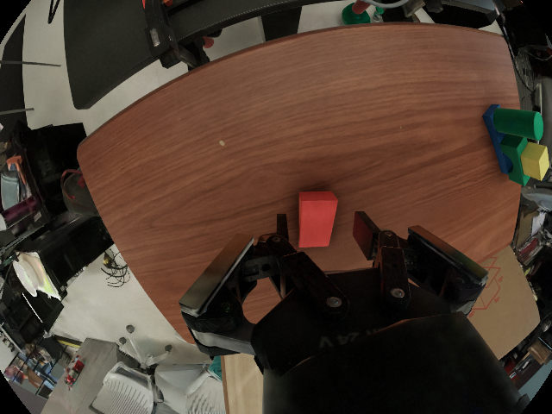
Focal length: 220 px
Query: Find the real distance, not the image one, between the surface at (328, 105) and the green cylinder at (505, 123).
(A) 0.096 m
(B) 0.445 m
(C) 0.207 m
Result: C
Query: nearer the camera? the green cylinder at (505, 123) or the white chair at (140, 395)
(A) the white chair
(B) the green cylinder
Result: B
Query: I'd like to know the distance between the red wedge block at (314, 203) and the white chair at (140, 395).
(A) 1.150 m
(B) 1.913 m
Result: B
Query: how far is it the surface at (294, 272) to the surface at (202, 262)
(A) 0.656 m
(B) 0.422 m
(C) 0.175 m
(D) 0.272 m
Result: C
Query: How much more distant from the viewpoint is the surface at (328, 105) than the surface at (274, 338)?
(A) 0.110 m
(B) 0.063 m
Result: A
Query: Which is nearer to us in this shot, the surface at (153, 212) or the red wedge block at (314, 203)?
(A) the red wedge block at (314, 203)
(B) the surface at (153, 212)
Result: A
